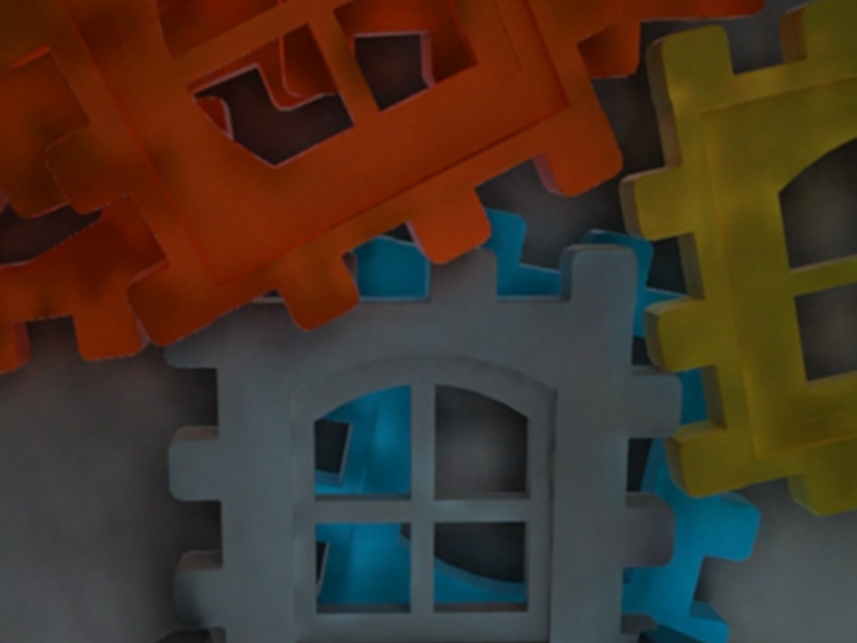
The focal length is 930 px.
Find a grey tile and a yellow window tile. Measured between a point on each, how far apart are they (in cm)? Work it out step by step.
Grey tile: at (283, 627), depth ≈ 10.1 cm
Yellow window tile: at (749, 147), depth ≈ 9.6 cm
Difference across the image ≈ 7.1 cm
Depth difference = 10.1 - 9.6 = 0.5 cm
Straight-line distance = √(difference across the image² + depth difference²) = √(7.1² + 0.5²) = 7.1 cm
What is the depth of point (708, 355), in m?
0.099
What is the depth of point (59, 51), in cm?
8.1
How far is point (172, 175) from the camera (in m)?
0.086
